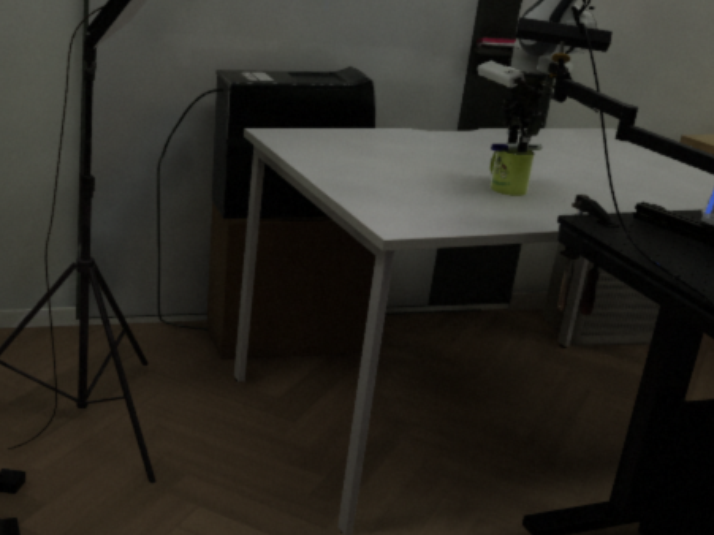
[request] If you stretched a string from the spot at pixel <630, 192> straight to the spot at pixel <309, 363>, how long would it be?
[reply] 3.5ft
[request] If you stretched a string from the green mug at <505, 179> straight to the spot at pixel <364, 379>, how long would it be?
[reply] 1.9ft
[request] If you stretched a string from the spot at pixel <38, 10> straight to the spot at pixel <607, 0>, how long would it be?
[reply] 5.7ft
